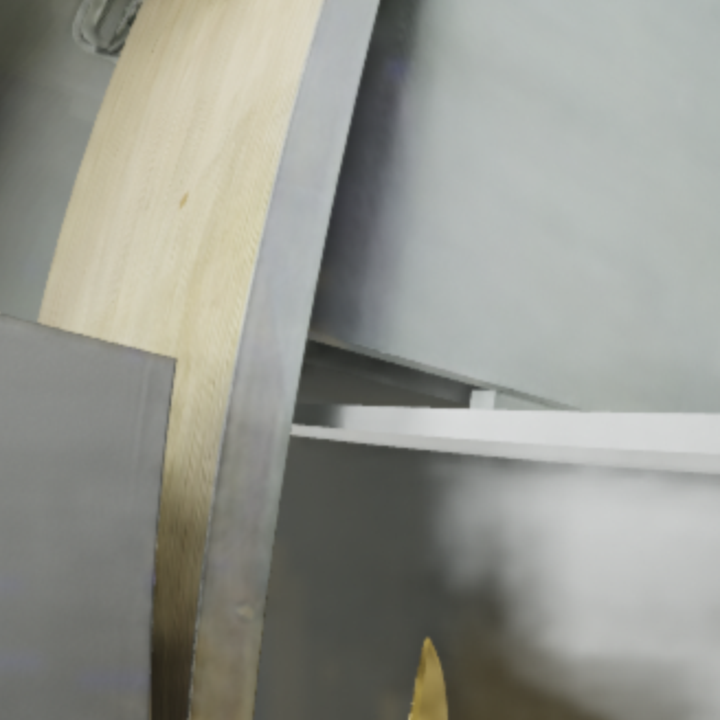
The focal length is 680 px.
(1) For this image, determine the depth of pixel column 334, row 93. Roughly is fine.
Solution: 28 centimetres
(2) Which of the two, pixel column 62, row 718 or pixel column 591, row 611, is further from the camera?
Solution: Pixel column 591, row 611
(3) Okay, pixel column 615, row 527 versus pixel column 156, row 255: which one's closer to the camera?
Solution: Pixel column 615, row 527
(4) How far away from the viewer does pixel column 598, row 104 sit? Roughly is fine.
Solution: 43 centimetres
(5) Now find how far pixel column 615, row 527 is from pixel column 591, row 611. Roughly is fine.
Solution: 4 centimetres
